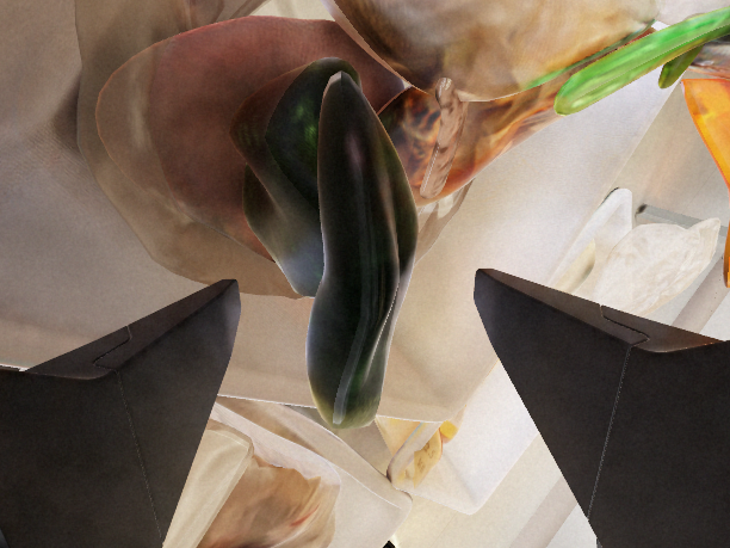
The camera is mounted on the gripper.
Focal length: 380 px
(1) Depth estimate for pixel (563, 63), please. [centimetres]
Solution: 18.2 cm
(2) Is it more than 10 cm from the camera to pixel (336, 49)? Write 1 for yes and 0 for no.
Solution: 1
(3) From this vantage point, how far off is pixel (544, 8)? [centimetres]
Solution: 17.1 cm
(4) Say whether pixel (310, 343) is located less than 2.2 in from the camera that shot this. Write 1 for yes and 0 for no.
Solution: 0
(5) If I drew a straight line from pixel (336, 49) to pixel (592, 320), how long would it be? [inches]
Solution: 9.4 in
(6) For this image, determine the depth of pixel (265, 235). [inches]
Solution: 7.9 in
